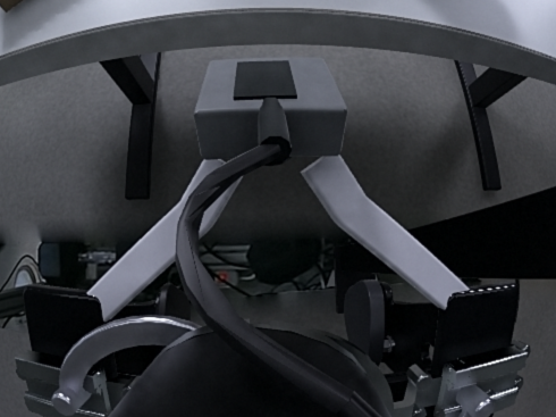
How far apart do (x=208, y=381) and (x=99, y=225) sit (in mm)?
929

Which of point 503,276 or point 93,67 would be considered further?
point 93,67

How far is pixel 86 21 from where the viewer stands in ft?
0.374

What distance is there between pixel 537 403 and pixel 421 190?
99.2 centimetres

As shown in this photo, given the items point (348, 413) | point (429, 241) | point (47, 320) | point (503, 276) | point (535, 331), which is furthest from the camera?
point (535, 331)

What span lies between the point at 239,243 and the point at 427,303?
29.44 inches

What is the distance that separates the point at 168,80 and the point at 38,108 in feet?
1.637

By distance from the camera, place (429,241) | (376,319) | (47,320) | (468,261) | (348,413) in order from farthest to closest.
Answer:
1. (429,241)
2. (468,261)
3. (376,319)
4. (47,320)
5. (348,413)

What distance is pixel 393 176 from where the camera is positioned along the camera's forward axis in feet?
2.906

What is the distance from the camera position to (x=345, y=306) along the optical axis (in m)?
0.167

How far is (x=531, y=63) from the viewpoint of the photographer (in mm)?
135

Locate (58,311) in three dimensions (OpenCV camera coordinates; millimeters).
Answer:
(-62, 30, 74)

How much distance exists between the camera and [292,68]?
2.70 inches

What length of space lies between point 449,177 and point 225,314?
102.4 centimetres

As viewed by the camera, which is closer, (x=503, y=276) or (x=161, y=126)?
(x=503, y=276)

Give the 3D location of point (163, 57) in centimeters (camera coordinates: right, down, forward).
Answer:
(-36.0, -48.4, 90.9)

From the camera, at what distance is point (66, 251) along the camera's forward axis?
2.634ft

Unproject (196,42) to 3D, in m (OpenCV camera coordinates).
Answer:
(-0.037, -0.078, 0.135)

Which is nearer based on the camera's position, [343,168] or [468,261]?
[343,168]

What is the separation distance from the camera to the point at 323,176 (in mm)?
74

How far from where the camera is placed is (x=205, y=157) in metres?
0.063

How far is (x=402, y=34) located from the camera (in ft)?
0.429

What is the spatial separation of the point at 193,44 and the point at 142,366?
14.6cm
